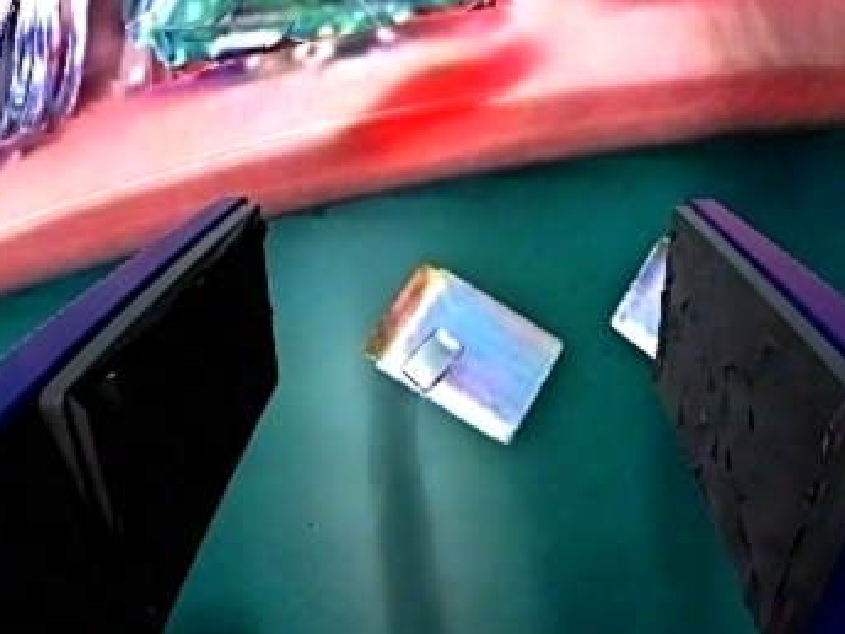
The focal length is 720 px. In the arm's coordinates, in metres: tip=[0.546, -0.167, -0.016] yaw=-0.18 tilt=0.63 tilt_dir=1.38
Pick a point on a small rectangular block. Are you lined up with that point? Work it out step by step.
Small rectangular block: pixel (514, 364)
Going straight down, the gripper lands at: (467, 378)
Error right in the picture: about 0.011 m
Error up in the picture: about 0.003 m
Picture right, in the arm's axes = (cos(yaw), sin(yaw)) = (cos(-0.18), sin(-0.18)) = (0.984, -0.179)
Picture up, in the arm's axes = (-sin(yaw), cos(yaw)) = (0.179, 0.984)
Move = error right * picture right + error up * picture up = 0.011 * (0.984, -0.179) + 0.003 * (0.179, 0.984) = (0.011, 0.001) m
Target = tip + move = (0.546, -0.167) + (0.011, 0.001) = (0.557, -0.166) m
Distance to move = sqrt(0.011^2 + 0.001^2) = 0.011 m
Lined up (within 0.02 m)? 0.011 < 0.02, so yes
